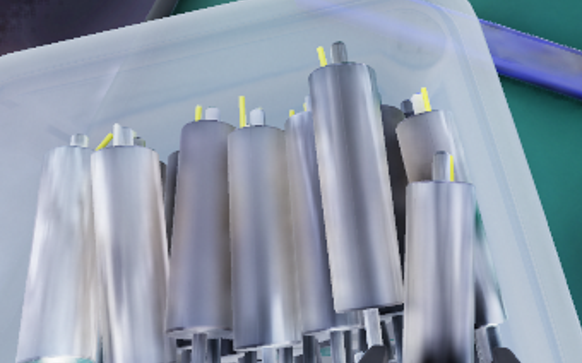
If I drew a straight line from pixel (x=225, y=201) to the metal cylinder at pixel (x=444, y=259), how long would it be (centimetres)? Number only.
5.5

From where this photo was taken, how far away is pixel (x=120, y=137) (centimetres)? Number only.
14.8

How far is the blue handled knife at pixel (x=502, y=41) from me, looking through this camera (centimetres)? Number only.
18.6

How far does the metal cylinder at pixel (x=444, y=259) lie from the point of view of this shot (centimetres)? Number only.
10.6

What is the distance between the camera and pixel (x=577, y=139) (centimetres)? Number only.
17.8

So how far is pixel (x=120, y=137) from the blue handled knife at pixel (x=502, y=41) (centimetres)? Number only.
12.3

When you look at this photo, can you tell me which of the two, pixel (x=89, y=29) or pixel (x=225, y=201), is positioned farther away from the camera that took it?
pixel (x=89, y=29)

